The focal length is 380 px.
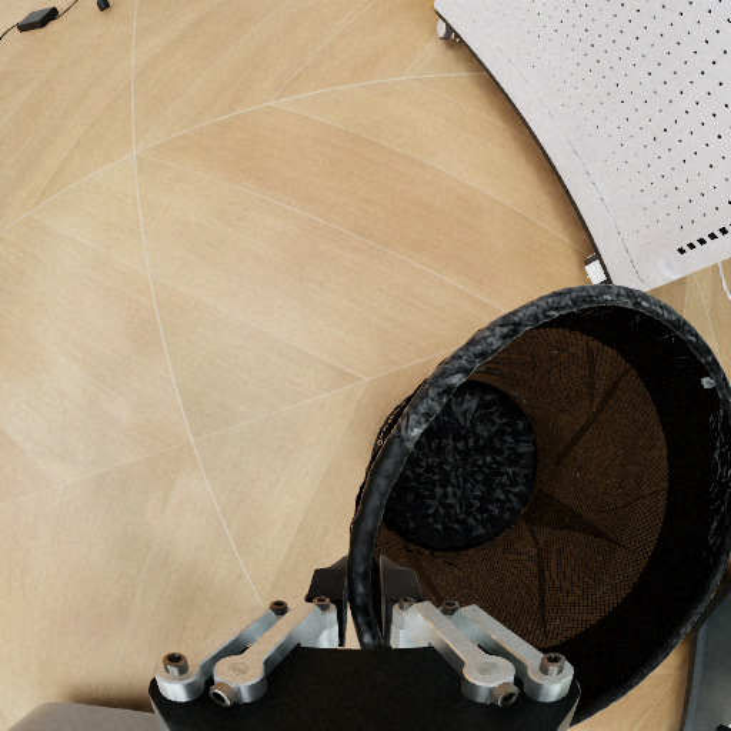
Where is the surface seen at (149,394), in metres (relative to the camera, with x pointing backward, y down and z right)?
(-0.368, 0.032, -0.240)

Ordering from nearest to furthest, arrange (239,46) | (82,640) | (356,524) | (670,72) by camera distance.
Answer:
(356,524) → (670,72) → (82,640) → (239,46)

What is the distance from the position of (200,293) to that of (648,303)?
1.323 ft

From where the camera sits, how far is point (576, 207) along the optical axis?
38.6 cm

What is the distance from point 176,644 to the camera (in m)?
0.335

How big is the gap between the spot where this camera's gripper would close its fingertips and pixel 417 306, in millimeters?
295

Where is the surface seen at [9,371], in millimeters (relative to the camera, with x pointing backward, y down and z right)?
(-347, 9, -485)

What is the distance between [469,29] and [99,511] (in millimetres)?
813

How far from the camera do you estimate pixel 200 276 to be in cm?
38.7

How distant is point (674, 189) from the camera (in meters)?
0.239

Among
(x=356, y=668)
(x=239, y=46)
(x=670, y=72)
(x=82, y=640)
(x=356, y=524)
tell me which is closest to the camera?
(x=356, y=668)

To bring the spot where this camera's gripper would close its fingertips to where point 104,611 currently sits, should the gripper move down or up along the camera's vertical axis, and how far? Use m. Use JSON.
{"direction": "down", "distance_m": 0.225}

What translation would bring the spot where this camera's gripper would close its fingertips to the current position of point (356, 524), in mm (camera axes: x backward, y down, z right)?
(40, -37, -3)

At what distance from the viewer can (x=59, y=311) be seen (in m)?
0.364

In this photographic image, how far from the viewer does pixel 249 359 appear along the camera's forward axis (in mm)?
383

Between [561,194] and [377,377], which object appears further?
[561,194]

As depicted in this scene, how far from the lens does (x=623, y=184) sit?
29.7cm

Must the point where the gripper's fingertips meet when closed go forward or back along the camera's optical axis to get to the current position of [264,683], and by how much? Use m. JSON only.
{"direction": "back", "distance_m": 0.109}

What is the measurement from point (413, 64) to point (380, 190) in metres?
0.265

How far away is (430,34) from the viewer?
0.464 m

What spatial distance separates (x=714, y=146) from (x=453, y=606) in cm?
37.5

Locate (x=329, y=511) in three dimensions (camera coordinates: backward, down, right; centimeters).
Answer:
(-37.4, 15.4, -3.8)

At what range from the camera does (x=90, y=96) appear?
15.66 inches

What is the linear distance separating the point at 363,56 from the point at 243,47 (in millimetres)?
196

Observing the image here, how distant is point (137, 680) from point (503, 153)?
0.899m

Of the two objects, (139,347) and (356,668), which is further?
(139,347)

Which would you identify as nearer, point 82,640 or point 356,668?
point 356,668
